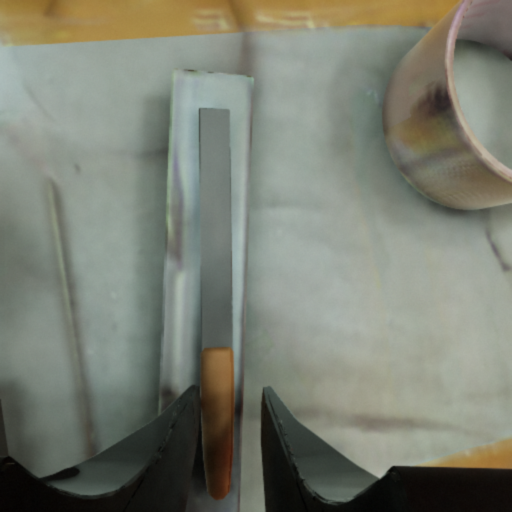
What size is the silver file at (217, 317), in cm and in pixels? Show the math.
Physical size ~ 14.1 cm
Edges: (216, 109), (218, 499)
Size in the image = sqrt((218 - 216)**2 + (499 - 109)**2) = 390 px
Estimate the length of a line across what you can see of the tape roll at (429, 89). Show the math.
Physical size ~ 7.7 cm
Edges: (447, 14), (447, 205)
Size in the image = 205 - 14 = 191 px
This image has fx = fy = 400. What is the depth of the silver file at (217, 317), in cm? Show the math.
Depth = focal length * physical size / size in the image = 400 * 14.1 / 390 = 14.5 cm
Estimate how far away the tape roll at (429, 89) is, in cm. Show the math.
Depth = focal length * physical size / size in the image = 400 * 7.7 / 191 = 16.1 cm
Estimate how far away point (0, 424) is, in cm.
16.0
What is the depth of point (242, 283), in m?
0.15
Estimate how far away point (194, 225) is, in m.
0.15
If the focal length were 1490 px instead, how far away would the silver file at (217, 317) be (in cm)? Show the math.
Depth = focal length * physical size / size in the image = 1490 * 14.1 / 390 = 53.9 cm
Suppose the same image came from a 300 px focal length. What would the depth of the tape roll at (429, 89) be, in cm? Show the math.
Depth = focal length * physical size / size in the image = 300 * 7.7 / 191 = 12.1 cm
